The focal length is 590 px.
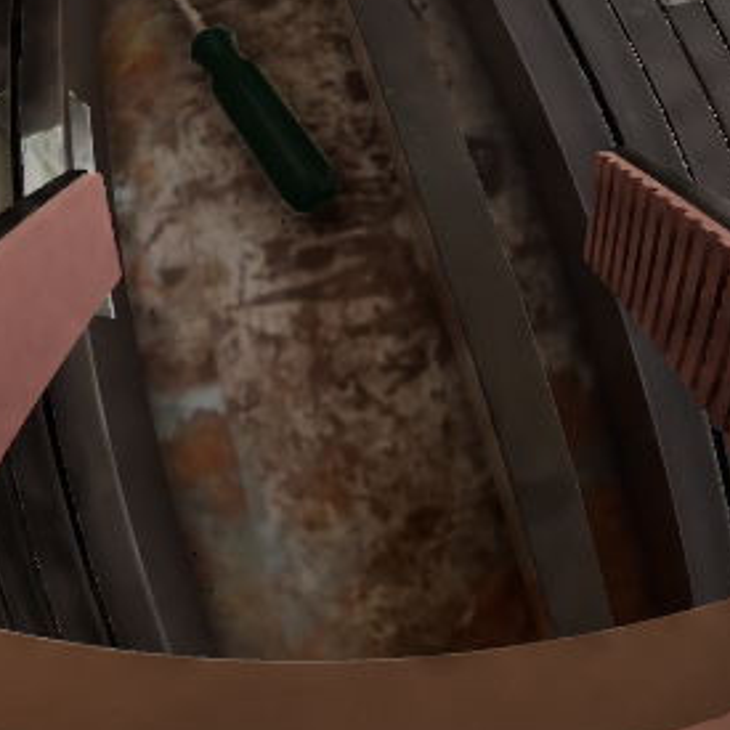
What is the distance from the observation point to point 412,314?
0.201m

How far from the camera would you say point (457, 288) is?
16.0cm

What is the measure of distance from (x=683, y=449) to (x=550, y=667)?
0.542 ft

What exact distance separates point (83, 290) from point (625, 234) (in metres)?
0.081

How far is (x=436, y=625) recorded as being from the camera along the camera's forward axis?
0.200m

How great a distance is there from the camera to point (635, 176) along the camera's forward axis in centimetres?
7.5

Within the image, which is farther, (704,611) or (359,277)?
(359,277)

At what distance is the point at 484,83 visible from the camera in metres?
0.200

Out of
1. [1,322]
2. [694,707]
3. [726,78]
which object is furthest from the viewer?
[726,78]

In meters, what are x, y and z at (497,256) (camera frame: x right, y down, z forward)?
(0.037, -0.030, 0.159)

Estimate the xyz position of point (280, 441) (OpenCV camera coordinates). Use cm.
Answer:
(-2.9, 2.7, 20.3)

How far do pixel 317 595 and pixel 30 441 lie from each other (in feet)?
0.364

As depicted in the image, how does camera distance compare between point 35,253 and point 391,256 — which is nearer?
point 35,253

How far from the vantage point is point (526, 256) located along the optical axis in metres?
0.199

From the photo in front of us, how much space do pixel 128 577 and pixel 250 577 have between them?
4.9cm

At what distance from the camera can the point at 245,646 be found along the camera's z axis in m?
0.204

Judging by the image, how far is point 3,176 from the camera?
190mm
